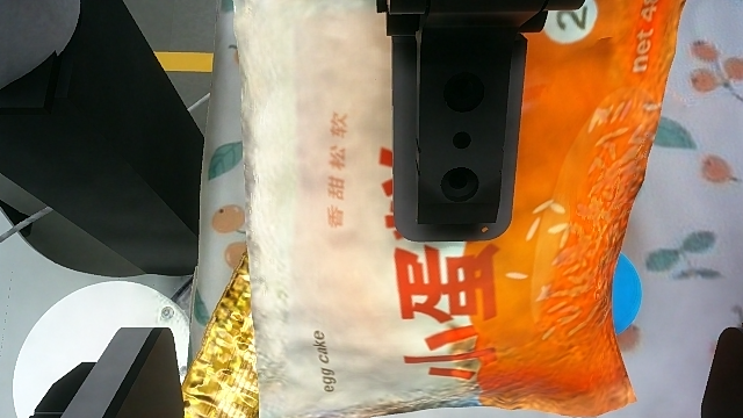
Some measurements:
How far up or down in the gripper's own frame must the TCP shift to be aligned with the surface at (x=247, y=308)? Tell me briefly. Go 5.5 inches down.
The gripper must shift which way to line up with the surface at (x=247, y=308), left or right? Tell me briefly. The surface at (x=247, y=308) is positioned to the gripper's left.
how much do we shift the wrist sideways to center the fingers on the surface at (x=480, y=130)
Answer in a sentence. Lining my fingers up with the surface at (x=480, y=130) takes a sideways move of 0.2 inches right.
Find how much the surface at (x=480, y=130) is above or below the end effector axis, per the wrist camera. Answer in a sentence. Measured in the wrist cam image, the surface at (x=480, y=130)'s vertical distance from the end effector's aim line is 1.4 inches up.
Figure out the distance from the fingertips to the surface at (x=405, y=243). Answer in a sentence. The distance separating the surface at (x=405, y=243) from the fingertips is 1.0 inches.
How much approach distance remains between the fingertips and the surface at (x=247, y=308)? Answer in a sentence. Moving straight along its axis, the tool tip reaches the level of the surface at (x=247, y=308) after 9.3 inches.
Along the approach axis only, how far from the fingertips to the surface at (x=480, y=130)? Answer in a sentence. Only counting the approach direction, the surface at (x=480, y=130) is forward of the fingertip plane by 0.4 inches.
